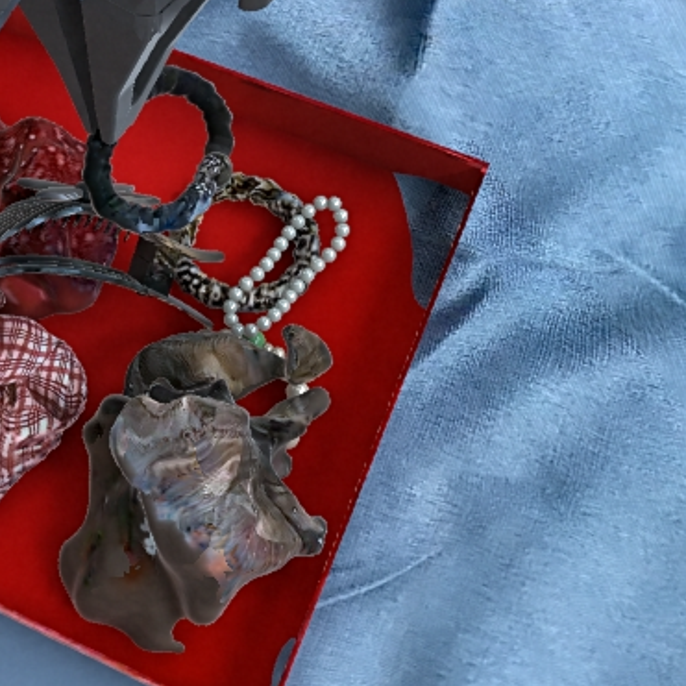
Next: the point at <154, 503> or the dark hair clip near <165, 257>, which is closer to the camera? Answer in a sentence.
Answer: The point at <154, 503> is the nearer one.
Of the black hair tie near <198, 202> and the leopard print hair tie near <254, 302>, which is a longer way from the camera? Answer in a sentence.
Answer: The leopard print hair tie is further.
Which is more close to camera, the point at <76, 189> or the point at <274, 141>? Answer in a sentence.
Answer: Pretty sure it's the point at <76, 189>.
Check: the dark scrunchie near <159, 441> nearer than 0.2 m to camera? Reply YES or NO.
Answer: NO
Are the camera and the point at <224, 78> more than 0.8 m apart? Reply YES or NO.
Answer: NO
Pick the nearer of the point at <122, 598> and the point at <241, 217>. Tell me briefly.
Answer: The point at <122, 598>, by the look of it.
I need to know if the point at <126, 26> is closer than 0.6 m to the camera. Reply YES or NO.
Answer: YES
